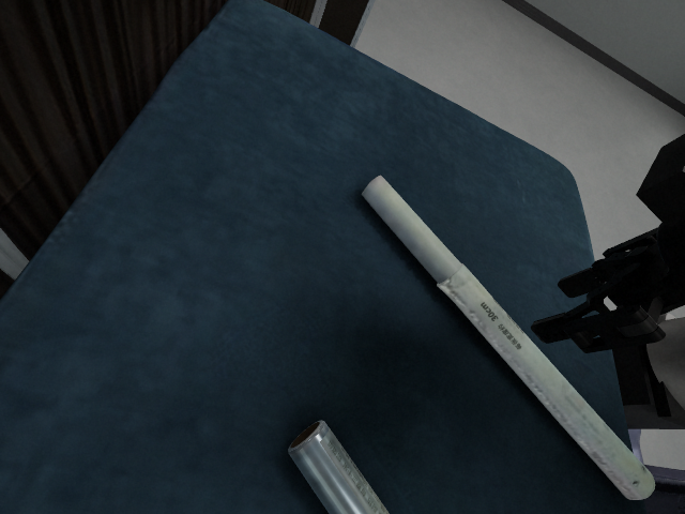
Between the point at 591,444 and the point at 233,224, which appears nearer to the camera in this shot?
the point at 233,224

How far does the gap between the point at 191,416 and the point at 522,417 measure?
1.203 ft

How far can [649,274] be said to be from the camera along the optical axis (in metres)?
0.263

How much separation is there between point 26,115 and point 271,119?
0.942 feet

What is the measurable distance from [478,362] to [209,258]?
33.3cm

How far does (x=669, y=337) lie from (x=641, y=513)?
25.5 centimetres

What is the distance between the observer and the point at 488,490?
357 millimetres

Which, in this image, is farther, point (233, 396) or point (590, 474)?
point (590, 474)

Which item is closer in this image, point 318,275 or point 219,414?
point 219,414

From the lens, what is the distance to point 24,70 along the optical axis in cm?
37.8

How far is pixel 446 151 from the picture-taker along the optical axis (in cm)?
57.2

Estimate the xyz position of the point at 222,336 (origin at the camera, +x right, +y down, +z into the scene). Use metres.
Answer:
(-0.112, 0.074, 0.322)

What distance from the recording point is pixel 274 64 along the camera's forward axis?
503 mm

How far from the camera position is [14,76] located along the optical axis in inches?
14.70

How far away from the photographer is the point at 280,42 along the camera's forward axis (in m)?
0.529

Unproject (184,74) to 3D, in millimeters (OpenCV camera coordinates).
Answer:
(-198, -229, 434)

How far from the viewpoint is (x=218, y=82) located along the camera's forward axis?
44.9 cm
